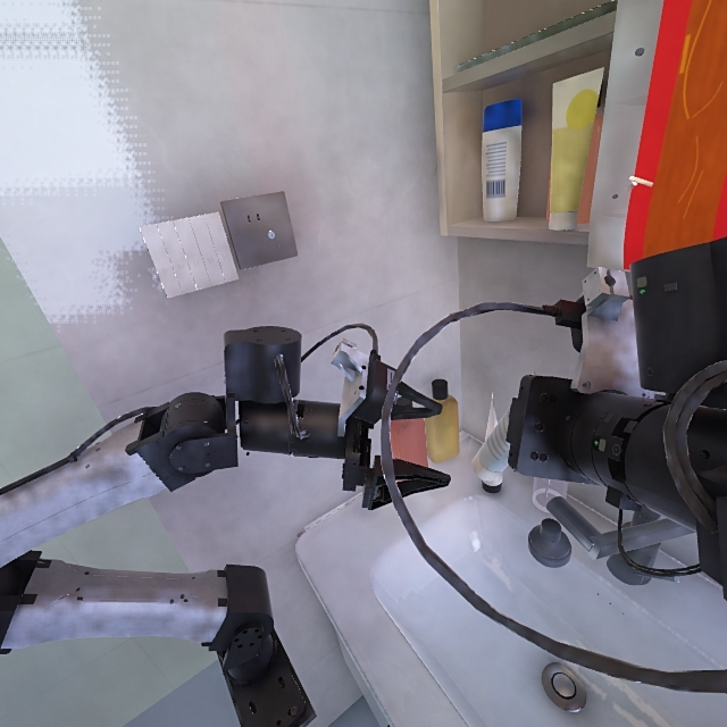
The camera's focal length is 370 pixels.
Operator: What's the as-the-crow-flies distance from the yellow white container at pixel (576, 139) to the dark grey tap at pixel (545, 546)?
Robot: 45.4 centimeters
Operator: Where along the depth axis is the dark grey tap at pixel (545, 546), counting from the camera?
Robot: 42.5 centimeters
Operator: How far back from the lens is the yellow white container at pixel (576, 139)?
Robot: 40.6 centimeters
Operator: From this vantage point, how far off is the white bottle at pixel (506, 157)?
Robot: 52.2 centimeters
Operator: Can you see whether pixel (266, 616) or pixel (354, 184) is farther from the camera?
Robot: pixel (354, 184)
Operator: Checking: how far is pixel (385, 341) from the white bottle at pixel (506, 157)?
Robot: 34.0 centimeters
